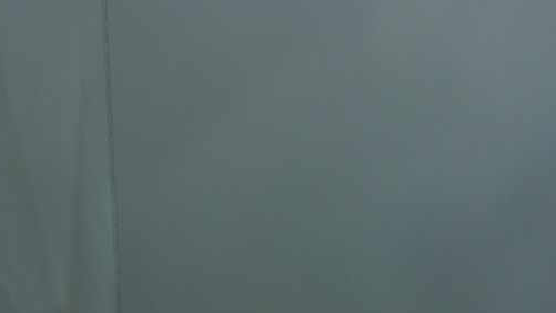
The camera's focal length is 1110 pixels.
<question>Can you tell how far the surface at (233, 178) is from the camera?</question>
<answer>1.62 meters</answer>
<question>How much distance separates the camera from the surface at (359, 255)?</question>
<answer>1.75 meters</answer>
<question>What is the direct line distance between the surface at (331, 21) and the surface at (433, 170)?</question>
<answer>0.31 meters</answer>
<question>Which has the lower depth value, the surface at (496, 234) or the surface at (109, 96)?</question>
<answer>the surface at (109, 96)</answer>
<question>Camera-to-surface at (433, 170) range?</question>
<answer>1.76 meters</answer>
